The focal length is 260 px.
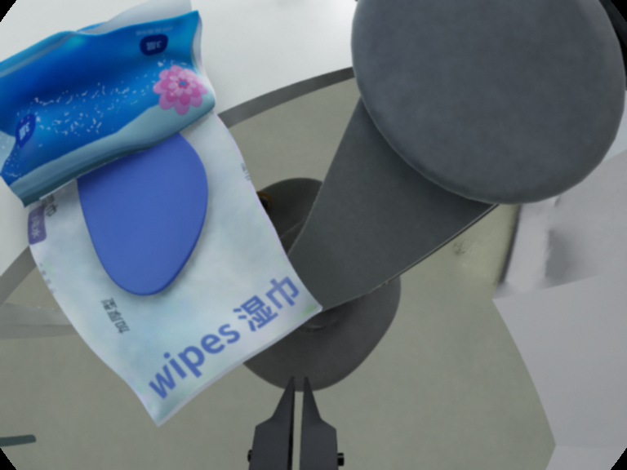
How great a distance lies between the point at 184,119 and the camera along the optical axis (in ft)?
0.418

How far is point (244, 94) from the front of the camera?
178 millimetres

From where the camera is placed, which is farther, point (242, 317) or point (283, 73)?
point (283, 73)

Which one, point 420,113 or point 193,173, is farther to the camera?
point 193,173

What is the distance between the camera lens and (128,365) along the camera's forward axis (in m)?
0.091

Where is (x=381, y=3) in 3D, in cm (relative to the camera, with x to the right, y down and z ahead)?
(3.0, -10.2, 8.0)

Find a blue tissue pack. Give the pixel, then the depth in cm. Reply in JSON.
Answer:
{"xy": [155, 77], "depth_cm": 10.7}

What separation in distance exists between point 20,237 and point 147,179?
0.103 metres

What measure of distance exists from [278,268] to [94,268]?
10.1 cm

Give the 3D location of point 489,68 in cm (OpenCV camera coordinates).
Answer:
(6.9, -6.5, 7.1)

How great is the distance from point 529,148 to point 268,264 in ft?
0.441

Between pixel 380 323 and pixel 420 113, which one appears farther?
pixel 380 323

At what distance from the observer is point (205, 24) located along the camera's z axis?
18.9 cm

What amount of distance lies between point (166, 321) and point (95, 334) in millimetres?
39

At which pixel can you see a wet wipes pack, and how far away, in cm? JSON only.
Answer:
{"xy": [202, 302], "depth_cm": 11.8}

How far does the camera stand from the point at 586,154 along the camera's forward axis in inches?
2.30

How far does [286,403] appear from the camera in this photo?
90 mm

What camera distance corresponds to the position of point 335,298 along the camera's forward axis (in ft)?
1.277

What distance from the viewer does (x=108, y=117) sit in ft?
0.317
